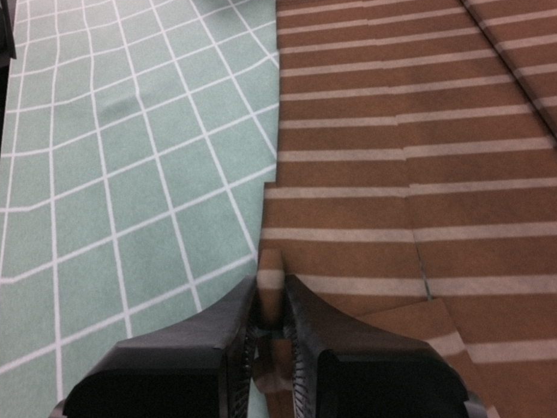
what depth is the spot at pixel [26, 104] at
Around 17.4 centimetres.
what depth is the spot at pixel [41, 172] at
Around 14.6 centimetres.
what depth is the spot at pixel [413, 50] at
Around 15.9 centimetres.
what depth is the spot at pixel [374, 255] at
Around 10.8 centimetres.
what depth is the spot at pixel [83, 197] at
Around 13.6 centimetres.
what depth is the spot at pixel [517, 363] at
Around 8.8 centimetres.
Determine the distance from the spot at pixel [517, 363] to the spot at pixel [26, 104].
I'd say 37.2 centimetres.
